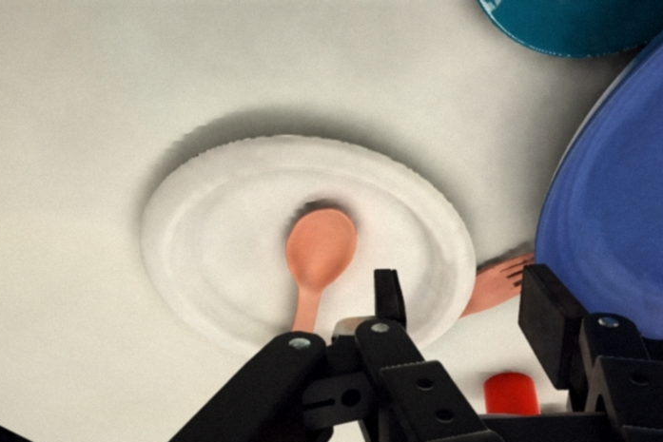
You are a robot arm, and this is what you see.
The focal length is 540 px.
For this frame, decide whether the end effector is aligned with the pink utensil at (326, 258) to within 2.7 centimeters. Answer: nope
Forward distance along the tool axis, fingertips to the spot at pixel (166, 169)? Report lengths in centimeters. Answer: approximately 10.3 centimeters
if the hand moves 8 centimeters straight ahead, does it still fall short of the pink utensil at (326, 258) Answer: yep
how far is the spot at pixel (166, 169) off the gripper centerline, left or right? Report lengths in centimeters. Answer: 12.6 centimeters left
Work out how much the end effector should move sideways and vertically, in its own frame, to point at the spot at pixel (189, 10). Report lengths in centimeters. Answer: 9.7 centimeters left, 8.3 centimeters up
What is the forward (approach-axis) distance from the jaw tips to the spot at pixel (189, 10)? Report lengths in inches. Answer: approximately 2.8 inches
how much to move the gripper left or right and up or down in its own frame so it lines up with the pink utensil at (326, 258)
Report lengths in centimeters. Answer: 5.0 centimeters left, 3.5 centimeters down
